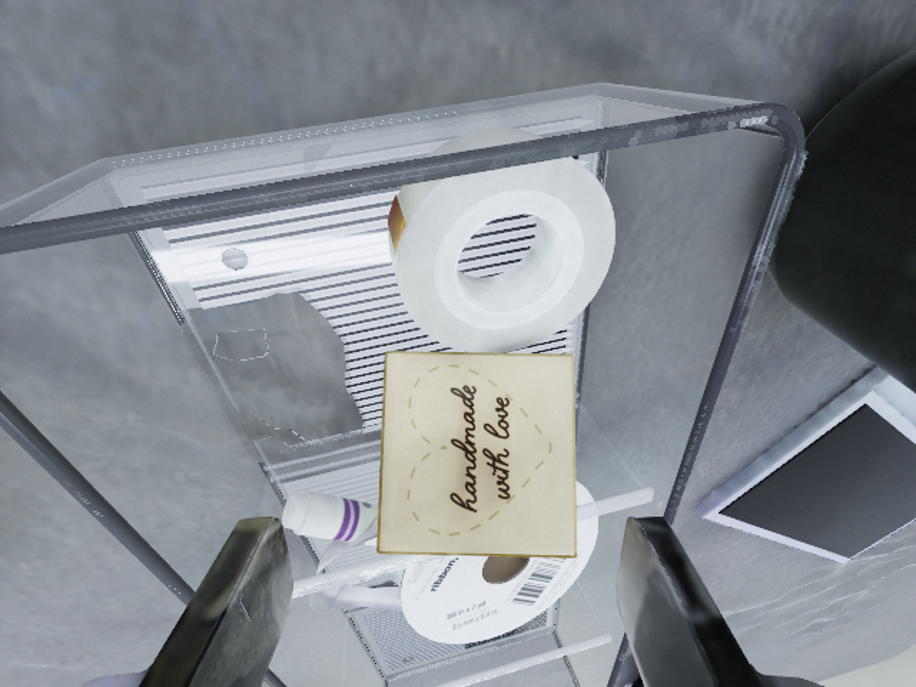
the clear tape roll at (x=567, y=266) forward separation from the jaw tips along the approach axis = 1.5 in
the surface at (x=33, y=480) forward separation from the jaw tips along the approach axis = 1.8 in
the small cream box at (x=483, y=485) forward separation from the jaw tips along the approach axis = 0.9 in
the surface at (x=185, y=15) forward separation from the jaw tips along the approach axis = 1.2 in
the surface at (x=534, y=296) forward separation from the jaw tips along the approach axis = 1.6 in
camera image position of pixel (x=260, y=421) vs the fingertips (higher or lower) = higher
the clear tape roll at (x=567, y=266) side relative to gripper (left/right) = right
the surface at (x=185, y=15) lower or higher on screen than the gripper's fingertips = higher
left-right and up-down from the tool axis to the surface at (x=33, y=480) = left 5.1 in, then down 0.9 in
